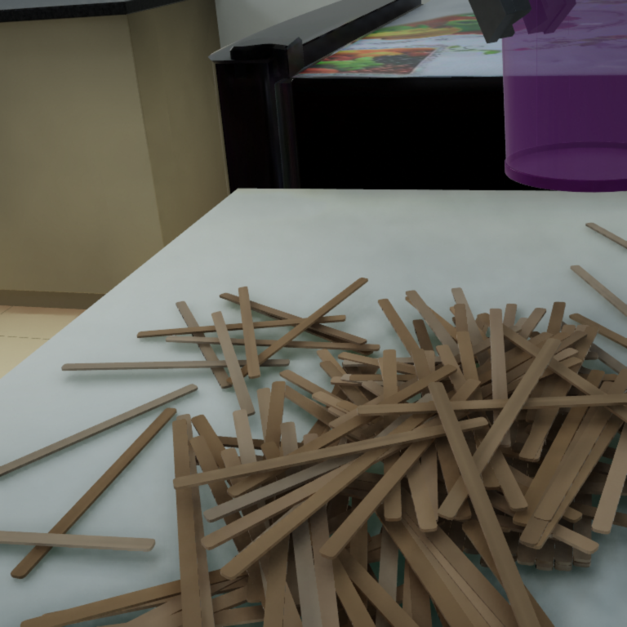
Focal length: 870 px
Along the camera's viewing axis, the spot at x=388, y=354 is 356 millimeters out.
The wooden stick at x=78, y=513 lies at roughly 308 millimeters from the camera.
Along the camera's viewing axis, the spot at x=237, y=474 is 282 millimeters out.
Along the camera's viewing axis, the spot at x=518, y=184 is 681 millimeters out.
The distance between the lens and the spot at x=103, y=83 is 2207 millimeters.
